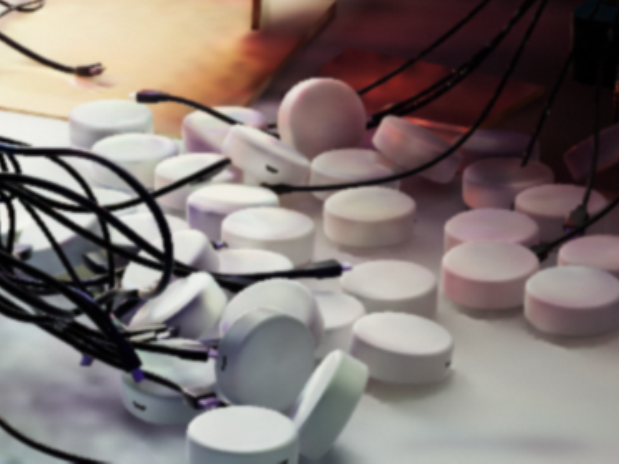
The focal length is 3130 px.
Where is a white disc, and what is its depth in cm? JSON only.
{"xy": [243, 140], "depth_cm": 171.2}
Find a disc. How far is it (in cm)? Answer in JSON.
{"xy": [488, 183], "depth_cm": 169.1}
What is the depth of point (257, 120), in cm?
179.6
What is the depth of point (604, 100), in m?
1.881
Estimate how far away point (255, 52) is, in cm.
195.9
